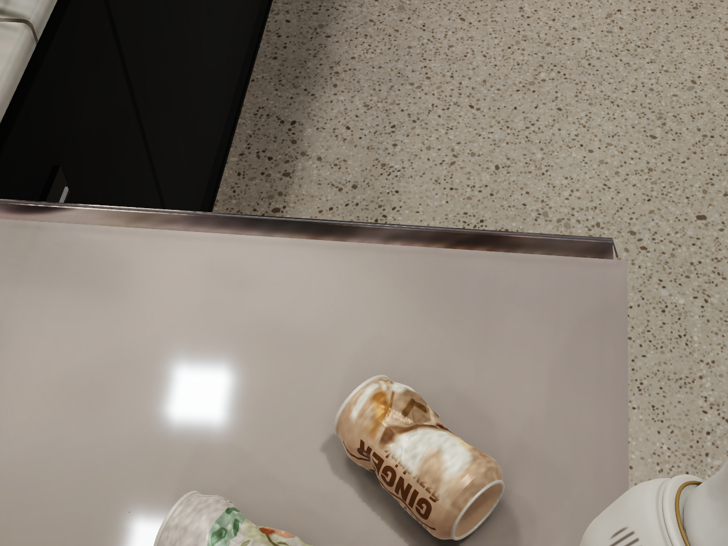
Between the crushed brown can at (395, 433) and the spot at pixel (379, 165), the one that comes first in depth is the crushed brown can at (395, 433).
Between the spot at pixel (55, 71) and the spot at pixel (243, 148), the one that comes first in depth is the spot at pixel (55, 71).
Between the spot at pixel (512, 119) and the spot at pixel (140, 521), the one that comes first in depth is the spot at pixel (140, 521).
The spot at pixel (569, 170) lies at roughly 2.07 m from the camera.
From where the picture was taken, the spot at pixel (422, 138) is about 2.13 m away.
